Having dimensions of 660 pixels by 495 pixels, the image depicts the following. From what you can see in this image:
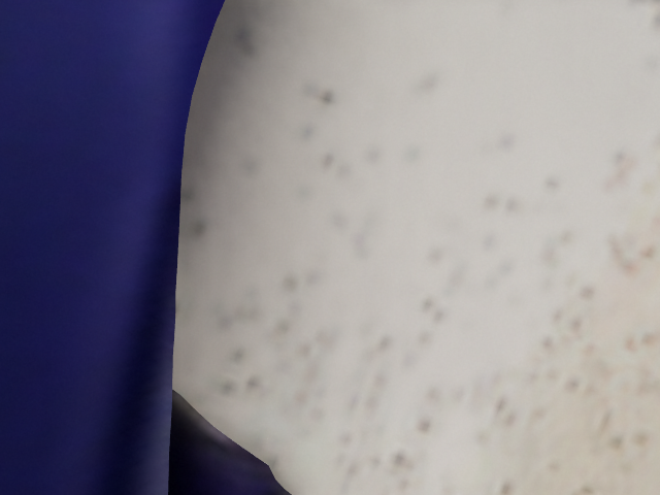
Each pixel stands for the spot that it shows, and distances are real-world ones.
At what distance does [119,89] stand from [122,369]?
1.49 inches

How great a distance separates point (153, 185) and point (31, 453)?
0.039 meters

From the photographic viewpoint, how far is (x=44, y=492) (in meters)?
0.120

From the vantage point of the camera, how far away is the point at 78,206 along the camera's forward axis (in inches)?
4.68

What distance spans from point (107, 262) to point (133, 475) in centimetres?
2.9

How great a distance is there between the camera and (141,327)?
0.400 feet

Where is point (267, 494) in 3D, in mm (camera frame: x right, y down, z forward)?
(-12, 46, 166)

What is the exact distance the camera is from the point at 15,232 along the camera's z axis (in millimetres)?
117

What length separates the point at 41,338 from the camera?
0.118m

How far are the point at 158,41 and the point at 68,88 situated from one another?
0.014 meters

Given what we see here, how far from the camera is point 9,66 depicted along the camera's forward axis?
0.384 feet

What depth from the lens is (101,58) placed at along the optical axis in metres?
0.120

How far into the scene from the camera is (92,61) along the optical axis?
0.120 metres

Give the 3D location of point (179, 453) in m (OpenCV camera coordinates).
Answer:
(-0.027, 0.037, 0.162)

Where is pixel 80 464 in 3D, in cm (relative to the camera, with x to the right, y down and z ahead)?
(-3.3, 2.9, 12.1)

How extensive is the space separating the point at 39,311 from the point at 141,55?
37 millimetres

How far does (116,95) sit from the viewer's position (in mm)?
121
